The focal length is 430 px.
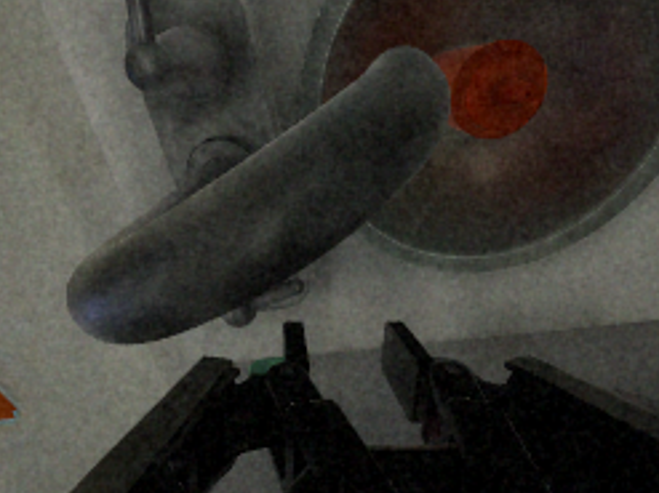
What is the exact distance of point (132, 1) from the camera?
0.140 metres

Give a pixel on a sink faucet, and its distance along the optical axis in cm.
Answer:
(201, 238), 5.9 cm

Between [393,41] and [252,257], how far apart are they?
0.217 meters

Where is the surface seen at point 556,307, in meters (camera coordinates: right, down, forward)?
(0.118, 0.036, 0.245)

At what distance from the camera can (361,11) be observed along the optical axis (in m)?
0.212

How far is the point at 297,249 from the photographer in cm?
6.2

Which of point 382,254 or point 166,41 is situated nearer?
point 166,41

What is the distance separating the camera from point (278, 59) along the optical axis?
204 mm

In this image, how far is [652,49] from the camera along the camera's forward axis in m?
0.212

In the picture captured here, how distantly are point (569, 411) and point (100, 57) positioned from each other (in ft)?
0.780

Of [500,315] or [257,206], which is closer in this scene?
[257,206]

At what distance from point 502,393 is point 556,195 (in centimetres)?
15.0

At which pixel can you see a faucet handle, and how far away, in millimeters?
(156, 70), 144 millimeters

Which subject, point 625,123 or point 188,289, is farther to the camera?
point 625,123

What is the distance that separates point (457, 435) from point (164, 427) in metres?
0.065

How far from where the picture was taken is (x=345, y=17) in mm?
195

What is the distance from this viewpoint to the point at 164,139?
0.669ft

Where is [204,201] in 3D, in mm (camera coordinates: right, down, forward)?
(-19, -6, 61)

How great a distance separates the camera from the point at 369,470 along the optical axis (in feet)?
0.252
